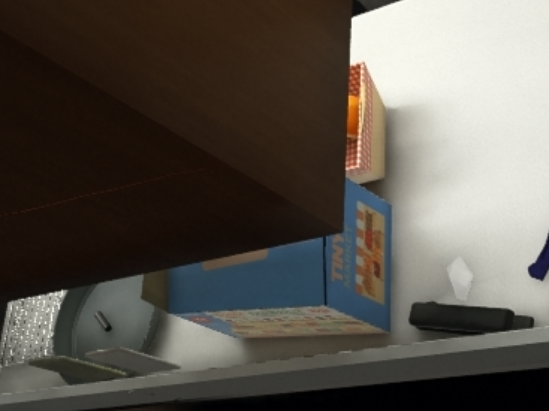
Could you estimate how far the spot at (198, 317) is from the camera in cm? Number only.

126.0

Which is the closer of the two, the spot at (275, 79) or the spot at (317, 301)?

spot at (275, 79)

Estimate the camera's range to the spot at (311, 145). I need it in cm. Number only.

66.3

